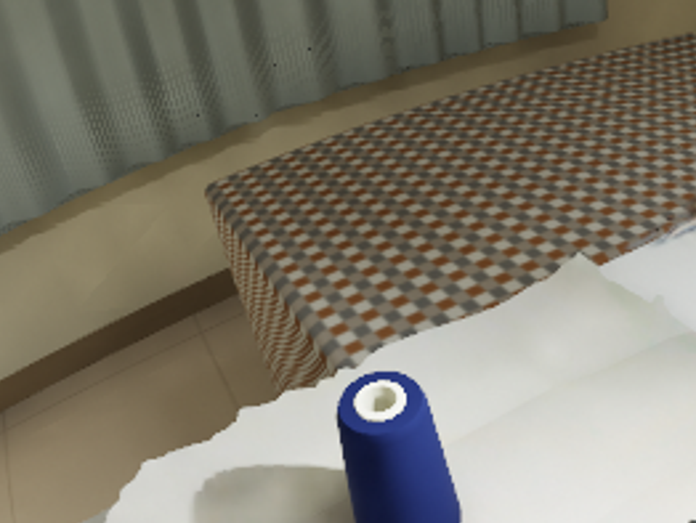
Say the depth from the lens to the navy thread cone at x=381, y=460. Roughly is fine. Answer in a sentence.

The z-distance from the camera to the navy thread cone at x=381, y=460 is 0.3 m.

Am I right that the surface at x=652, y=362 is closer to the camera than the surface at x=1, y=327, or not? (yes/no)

Yes.

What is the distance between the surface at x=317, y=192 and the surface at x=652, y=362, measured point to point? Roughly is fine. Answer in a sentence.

Between the surface at x=317, y=192 and the surface at x=652, y=362, the distance is 0.5 m.

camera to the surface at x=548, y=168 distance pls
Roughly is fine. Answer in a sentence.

The distance from the camera to the surface at x=548, y=168 comes out to 0.8 m.

